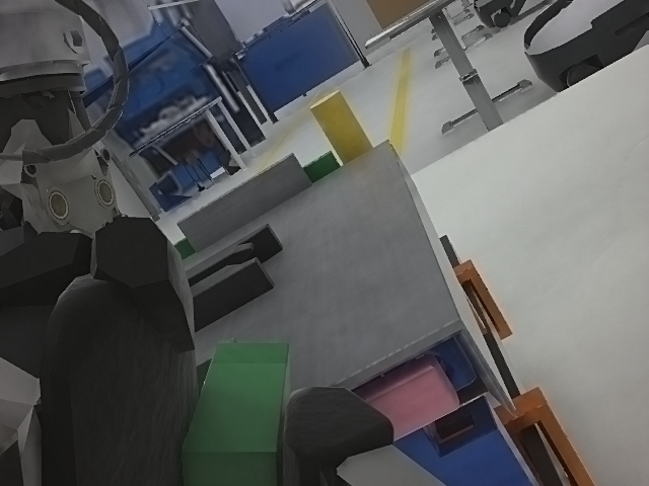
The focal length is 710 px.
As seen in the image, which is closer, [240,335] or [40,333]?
[40,333]

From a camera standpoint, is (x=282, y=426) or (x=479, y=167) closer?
(x=282, y=426)

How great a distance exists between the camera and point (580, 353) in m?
0.297

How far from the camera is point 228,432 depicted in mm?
92

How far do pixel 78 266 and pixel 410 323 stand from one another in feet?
0.214

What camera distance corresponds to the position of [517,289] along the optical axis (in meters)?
0.377

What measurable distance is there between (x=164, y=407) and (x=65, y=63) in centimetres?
28.1

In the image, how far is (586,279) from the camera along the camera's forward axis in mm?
346

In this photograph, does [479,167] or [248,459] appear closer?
[248,459]

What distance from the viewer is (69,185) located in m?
0.335

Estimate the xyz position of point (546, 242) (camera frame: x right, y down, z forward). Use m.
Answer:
(0.126, 0.000, 0.406)

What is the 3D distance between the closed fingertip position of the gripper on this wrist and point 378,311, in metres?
0.040

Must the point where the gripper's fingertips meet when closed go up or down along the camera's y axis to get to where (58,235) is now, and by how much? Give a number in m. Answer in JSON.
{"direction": "up", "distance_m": 0.031}

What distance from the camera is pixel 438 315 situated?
12.2cm

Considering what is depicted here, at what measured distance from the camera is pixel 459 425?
0.478ft

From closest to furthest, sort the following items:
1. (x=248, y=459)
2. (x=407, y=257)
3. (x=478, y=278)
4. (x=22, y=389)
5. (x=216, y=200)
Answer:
1. (x=22, y=389)
2. (x=248, y=459)
3. (x=407, y=257)
4. (x=478, y=278)
5. (x=216, y=200)

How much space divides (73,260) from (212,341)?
0.349ft

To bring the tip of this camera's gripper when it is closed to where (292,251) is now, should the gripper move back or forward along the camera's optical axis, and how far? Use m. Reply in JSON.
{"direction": "forward", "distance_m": 0.104}

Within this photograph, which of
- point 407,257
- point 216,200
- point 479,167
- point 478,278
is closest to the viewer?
point 407,257

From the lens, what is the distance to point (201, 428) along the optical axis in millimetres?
93

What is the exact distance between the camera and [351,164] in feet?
0.916

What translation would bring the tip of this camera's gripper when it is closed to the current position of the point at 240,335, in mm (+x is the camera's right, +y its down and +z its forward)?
(-9, -8, 62)

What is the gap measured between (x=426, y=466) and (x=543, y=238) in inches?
11.72

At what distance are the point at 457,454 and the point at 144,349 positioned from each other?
80 mm

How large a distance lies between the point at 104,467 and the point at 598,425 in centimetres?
22.3

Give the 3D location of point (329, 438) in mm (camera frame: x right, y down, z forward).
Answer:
(1, 23, 83)

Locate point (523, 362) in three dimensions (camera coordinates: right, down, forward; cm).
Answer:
(8.8, 5.3, 31.4)
